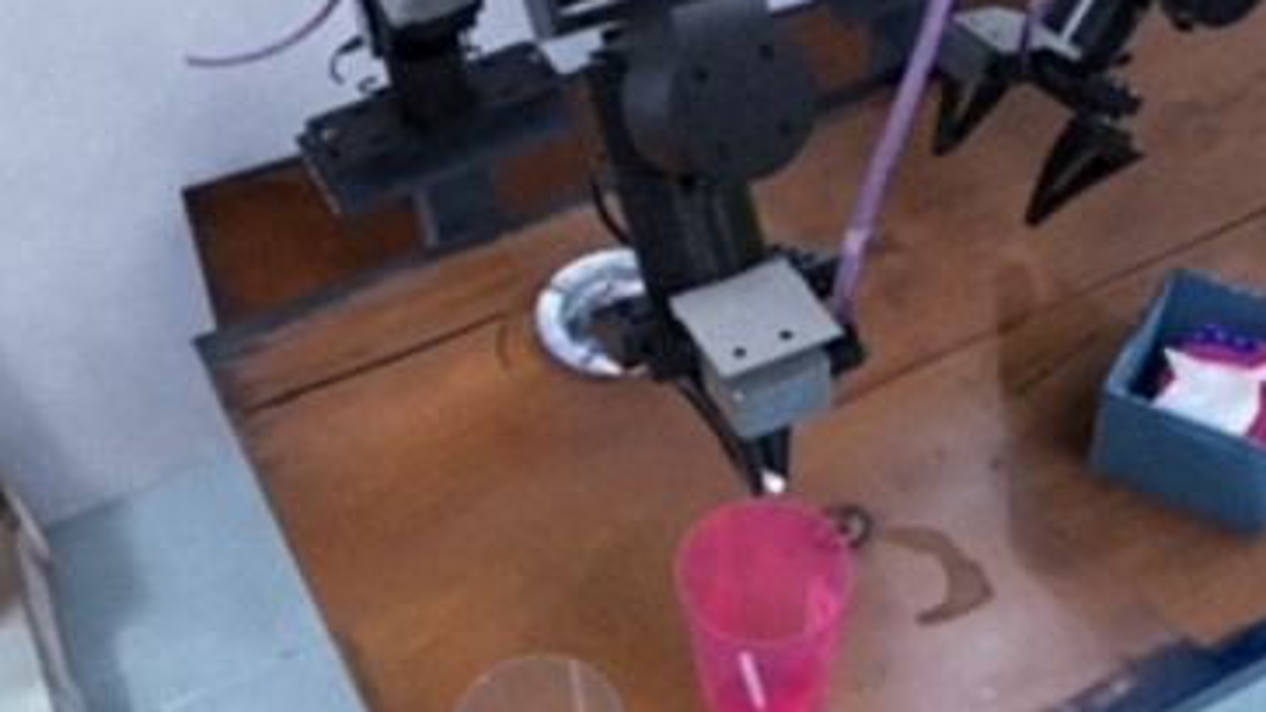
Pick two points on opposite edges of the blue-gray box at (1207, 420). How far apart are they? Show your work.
Physical span ≈ 14.1 cm
Edges: (1174, 505), (1258, 293)
Span in pixels = √((1258 - 1174)² + (505 - 293)²) = 228 px
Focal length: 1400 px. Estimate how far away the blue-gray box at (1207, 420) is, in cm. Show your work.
Depth = focal length · physical span / span in pixels = 1400 · 14.1 / 228 = 86.6 cm
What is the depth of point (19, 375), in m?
1.69
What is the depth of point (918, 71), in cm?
47.3
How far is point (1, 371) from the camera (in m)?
1.67
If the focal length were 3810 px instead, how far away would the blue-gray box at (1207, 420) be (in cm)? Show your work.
Depth = focal length · physical span / span in pixels = 3810 · 14.1 / 228 = 235.6 cm
